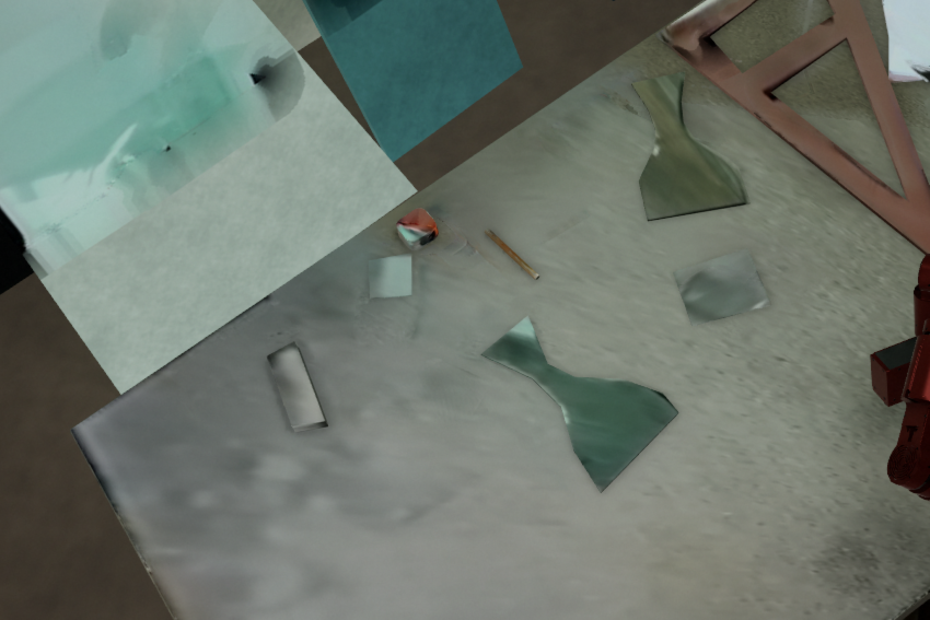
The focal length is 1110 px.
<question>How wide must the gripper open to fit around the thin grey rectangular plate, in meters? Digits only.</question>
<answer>0.14</answer>
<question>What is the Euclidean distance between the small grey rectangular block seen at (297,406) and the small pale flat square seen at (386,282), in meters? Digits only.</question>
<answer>0.29</answer>
